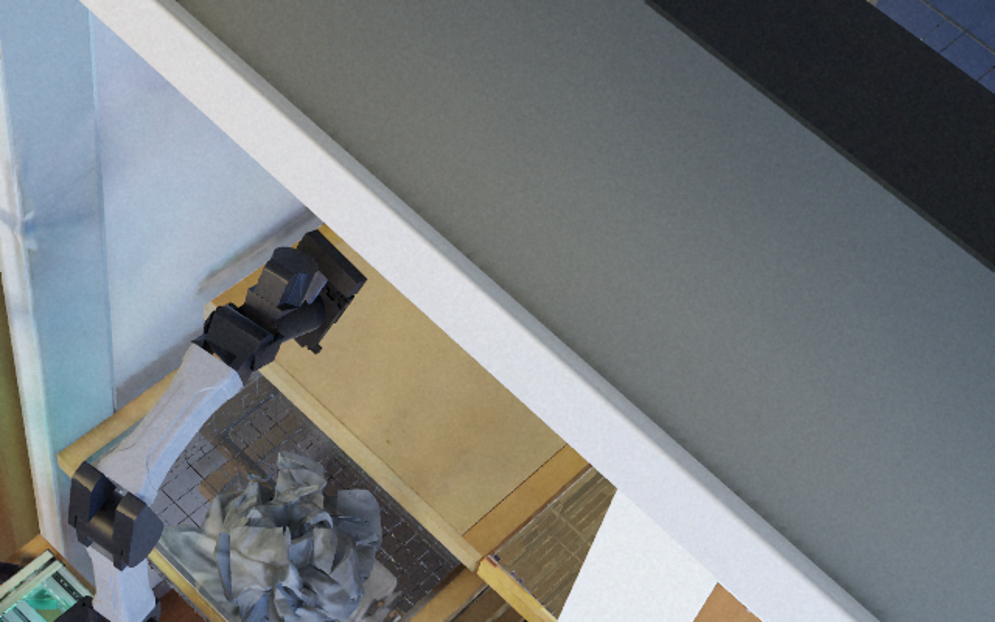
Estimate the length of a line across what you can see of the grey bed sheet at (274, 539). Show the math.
Physical size ≈ 24.4 cm
Edges: (223, 519), (368, 577)
Size in the image = √((368 − 223)² + (577 − 519)²) = 156 px
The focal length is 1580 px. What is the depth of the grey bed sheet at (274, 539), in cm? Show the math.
Depth = focal length × physical size ÷ size in the image = 1580 × 24.4 ÷ 156 = 247.1 cm
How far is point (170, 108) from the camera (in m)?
2.126
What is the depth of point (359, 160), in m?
1.316
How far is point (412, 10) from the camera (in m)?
1.149
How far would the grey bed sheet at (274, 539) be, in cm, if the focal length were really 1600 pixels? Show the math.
Depth = focal length × physical size ÷ size in the image = 1600 × 24.4 ÷ 156 = 250.3 cm
